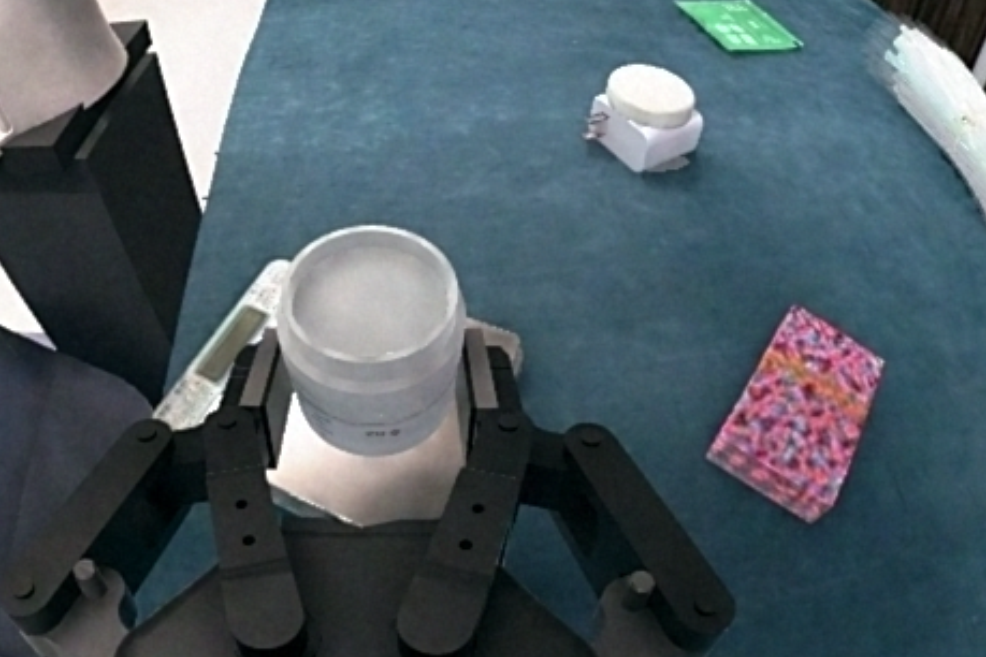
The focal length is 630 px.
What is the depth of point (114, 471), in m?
0.120
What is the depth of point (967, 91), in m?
0.353
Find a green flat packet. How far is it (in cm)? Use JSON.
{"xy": [740, 20], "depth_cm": 50.5}
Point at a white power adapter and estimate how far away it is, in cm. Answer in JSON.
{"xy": [611, 129], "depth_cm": 36.5}
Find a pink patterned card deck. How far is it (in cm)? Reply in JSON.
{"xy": [821, 400], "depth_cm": 23.0}
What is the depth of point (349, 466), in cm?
22.0
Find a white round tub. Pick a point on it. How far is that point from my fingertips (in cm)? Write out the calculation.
Where the fingertips would meet: pixel (373, 362), depth ≈ 17.8 cm
White round tub: pixel (370, 376), depth ≈ 14.5 cm
Forward = object depth - fingertip depth = 14.5 - 17.8 = -3.3 cm
Right of the fingertips ≈ 0.1 cm
Down from the fingertips ≈ -0.3 cm
Straight-line distance = sqrt(forward^2 + right^2 + down^2) = sqrt((-3.3)^2 + 0.1^2 + (-0.3)^2) = 3.3 cm
